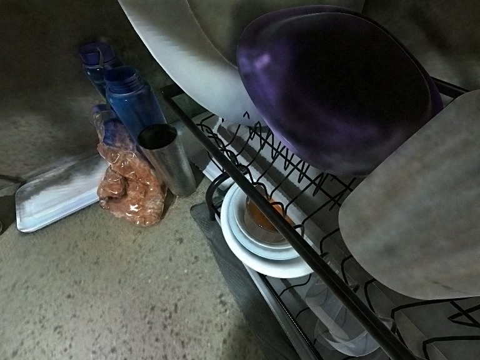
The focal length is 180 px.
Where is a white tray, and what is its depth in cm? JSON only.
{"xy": [62, 199], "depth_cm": 47.7}
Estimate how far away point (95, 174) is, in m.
0.52
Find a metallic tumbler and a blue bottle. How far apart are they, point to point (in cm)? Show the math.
Metallic tumbler: at (165, 140), depth ≈ 41.8 cm
Blue bottle: at (131, 112), depth ≈ 34.5 cm
Offset across the image ≈ 5.4 cm
Depth offset = 41.8 - 34.5 = 7.3 cm
Distance = √(offset across the image² + depth offset²) = √(5.4² + 7.3²) = 9.1 cm
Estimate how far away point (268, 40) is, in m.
0.15
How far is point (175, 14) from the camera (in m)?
0.13
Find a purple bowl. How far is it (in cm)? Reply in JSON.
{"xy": [364, 100], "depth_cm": 14.6}
